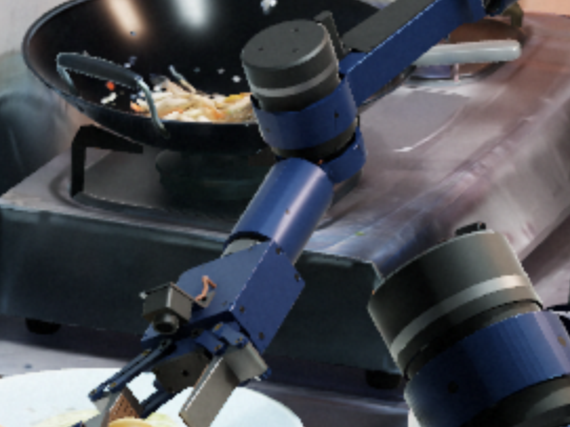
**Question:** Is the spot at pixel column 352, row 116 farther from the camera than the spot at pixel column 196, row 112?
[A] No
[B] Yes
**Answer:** A

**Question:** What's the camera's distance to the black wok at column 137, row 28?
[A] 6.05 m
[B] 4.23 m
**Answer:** B

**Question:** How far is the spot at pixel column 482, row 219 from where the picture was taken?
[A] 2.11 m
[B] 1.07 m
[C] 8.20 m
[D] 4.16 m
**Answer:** D

